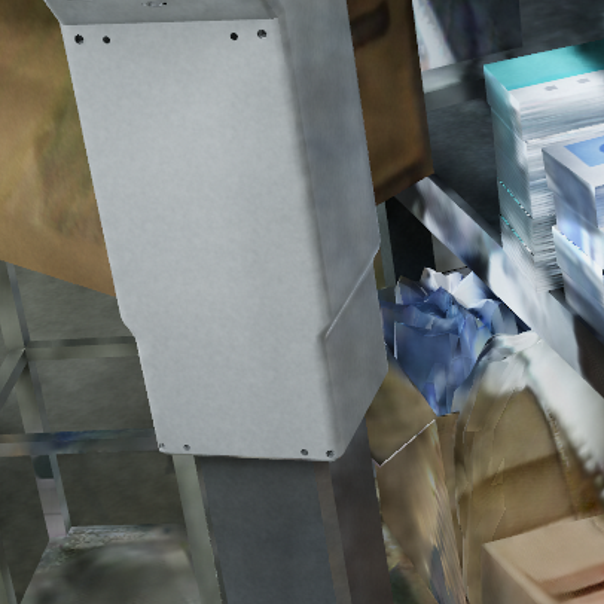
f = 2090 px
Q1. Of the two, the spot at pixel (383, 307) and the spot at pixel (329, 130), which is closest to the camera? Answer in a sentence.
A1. Of the spot at pixel (383, 307) and the spot at pixel (329, 130), the lower depth value goes to the spot at pixel (329, 130).

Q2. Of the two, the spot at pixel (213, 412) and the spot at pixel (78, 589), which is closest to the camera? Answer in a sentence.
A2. Of the spot at pixel (213, 412) and the spot at pixel (78, 589), the lower depth value goes to the spot at pixel (213, 412).

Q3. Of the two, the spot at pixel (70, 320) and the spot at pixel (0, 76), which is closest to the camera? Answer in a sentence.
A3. Of the spot at pixel (70, 320) and the spot at pixel (0, 76), the lower depth value goes to the spot at pixel (0, 76).

